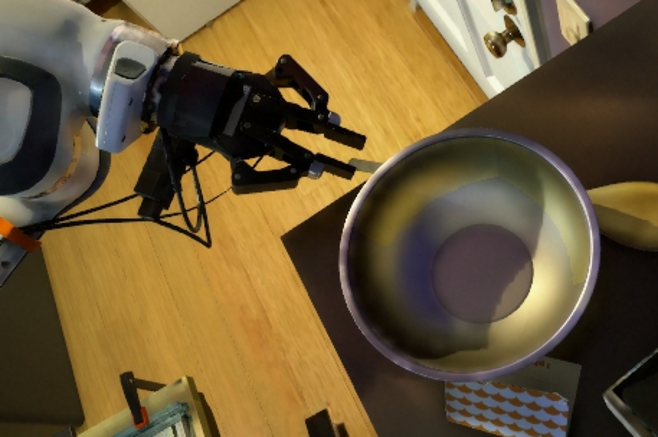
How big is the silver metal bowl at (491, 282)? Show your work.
Physical span ≈ 19.6 cm
Edges: (339, 255), (600, 255)
Span in the image = 600 − 339 = 261 px
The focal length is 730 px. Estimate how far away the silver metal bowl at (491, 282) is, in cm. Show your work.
Depth = focal length × physical span / span in the image = 730 × 19.6 / 261 = 54.8 cm
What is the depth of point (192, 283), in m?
2.47
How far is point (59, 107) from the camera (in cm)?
59.5
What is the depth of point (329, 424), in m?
2.02
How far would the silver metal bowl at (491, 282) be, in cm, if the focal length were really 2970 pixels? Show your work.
Depth = focal length × physical span / span in the image = 2970 × 19.6 / 261 = 223.0 cm
